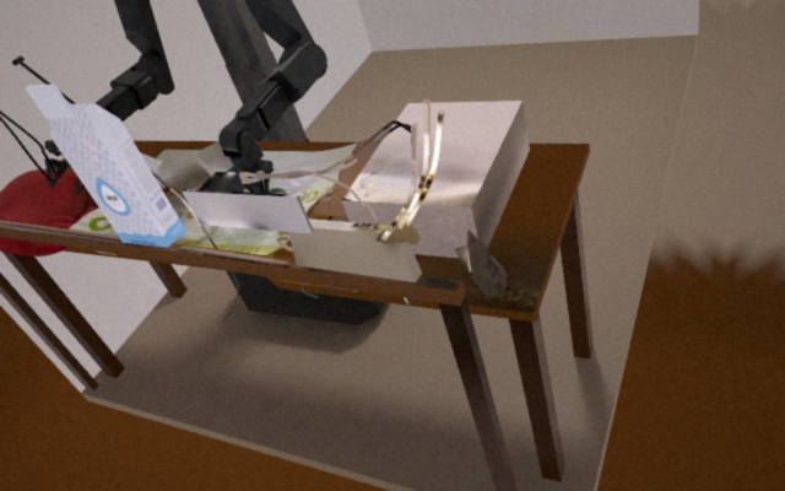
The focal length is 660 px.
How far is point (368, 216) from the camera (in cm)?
144.9
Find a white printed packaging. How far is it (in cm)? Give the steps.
Location: (82, 133)
Edges: (54, 83), (167, 247)
Apparent size = √((167 - 54)² + (247 - 83)²) = 199 px
Actual size ≈ 41.5 cm
Distance = focal length × actual size / apparent size = 660 × 41.5 / 199 = 137.6 cm
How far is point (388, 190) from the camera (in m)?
1.430
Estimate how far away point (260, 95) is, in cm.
162.2
